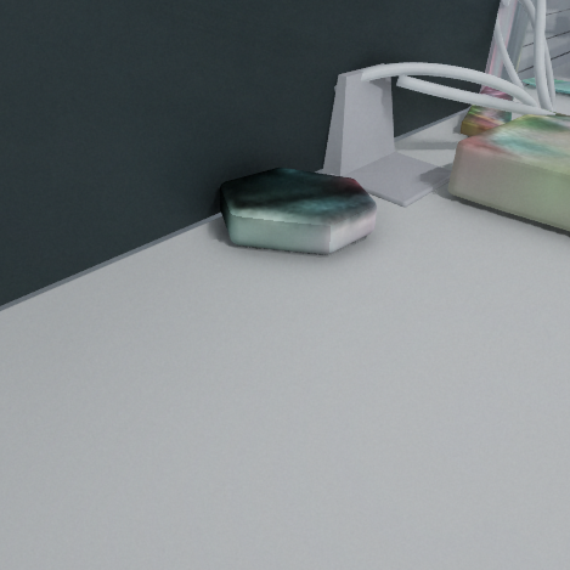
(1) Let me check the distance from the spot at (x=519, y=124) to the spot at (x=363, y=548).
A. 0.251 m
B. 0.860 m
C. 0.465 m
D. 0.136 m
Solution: A. 0.251 m
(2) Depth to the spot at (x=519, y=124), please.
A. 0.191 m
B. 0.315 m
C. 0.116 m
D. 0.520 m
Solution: B. 0.315 m
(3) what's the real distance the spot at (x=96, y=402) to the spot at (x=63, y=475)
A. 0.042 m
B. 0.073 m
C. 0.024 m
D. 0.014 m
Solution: C. 0.024 m
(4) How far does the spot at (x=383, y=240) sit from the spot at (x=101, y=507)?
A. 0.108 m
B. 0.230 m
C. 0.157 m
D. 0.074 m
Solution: C. 0.157 m
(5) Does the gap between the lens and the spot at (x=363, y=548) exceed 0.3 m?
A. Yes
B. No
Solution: B. No
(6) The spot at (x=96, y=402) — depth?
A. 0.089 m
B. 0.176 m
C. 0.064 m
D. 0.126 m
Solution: B. 0.176 m
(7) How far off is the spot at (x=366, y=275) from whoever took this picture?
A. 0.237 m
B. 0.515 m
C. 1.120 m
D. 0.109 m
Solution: A. 0.237 m
